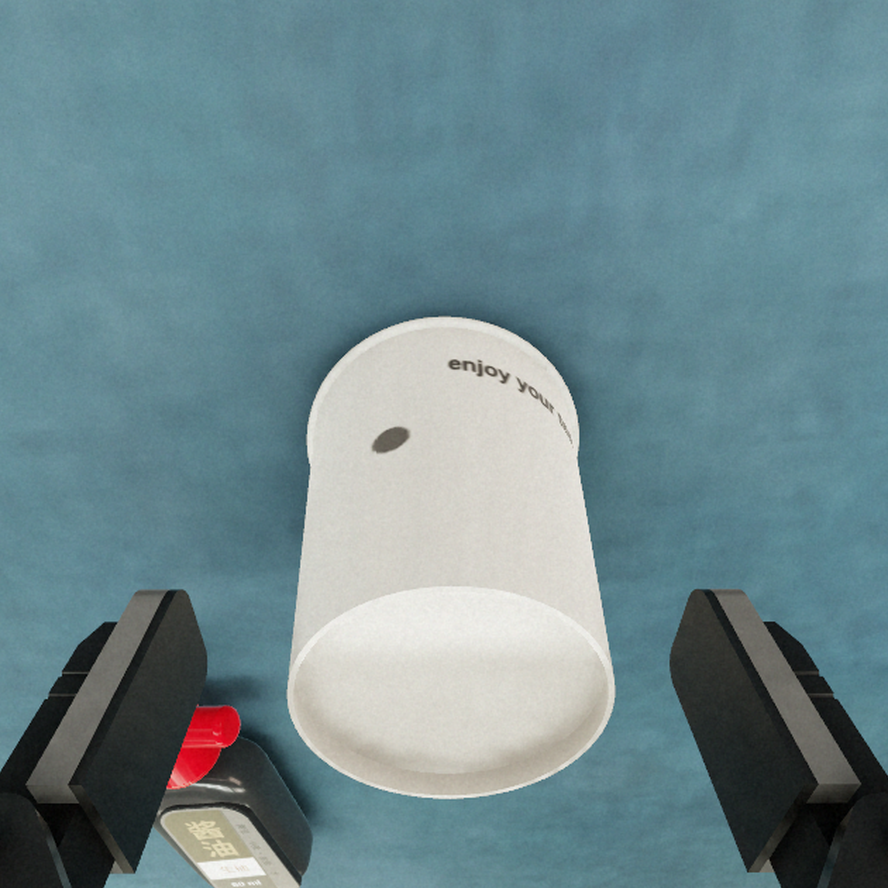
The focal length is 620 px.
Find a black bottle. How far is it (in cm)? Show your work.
Location: (238, 836)
Edge pixels: (192, 868), (291, 794)
Span in the image = √((291 - 192)² + (868 - 794)²) = 124 px
True span ≈ 4.9 cm
Distance from the camera = focal length × true span / span in the image = 620 × 4.9 / 124 = 24.5 cm
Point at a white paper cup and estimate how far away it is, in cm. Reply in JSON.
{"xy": [432, 474], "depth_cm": 10.5}
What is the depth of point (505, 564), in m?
0.090
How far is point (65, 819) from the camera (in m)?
0.073
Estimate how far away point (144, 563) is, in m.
0.197
